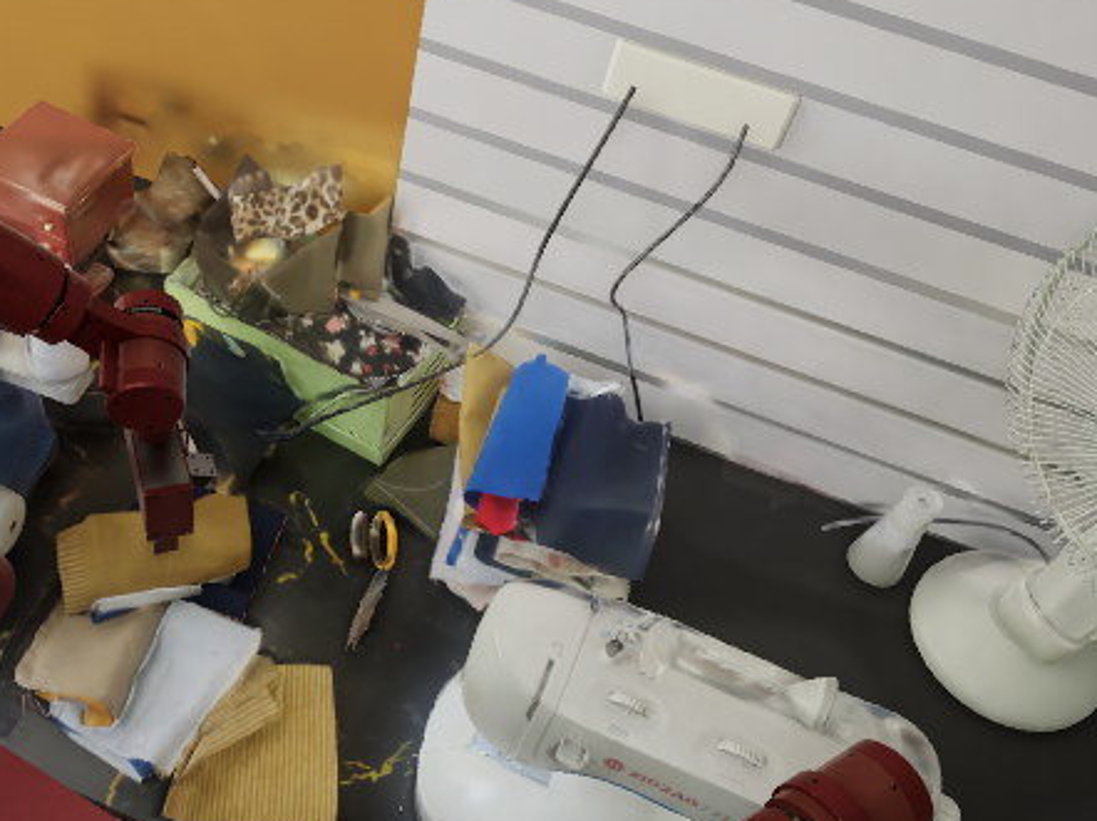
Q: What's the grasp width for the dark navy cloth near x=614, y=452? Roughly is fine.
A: 0.1 metres.
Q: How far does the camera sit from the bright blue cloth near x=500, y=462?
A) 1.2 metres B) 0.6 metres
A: A
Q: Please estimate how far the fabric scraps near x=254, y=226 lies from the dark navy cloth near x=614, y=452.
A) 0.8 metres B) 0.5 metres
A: B
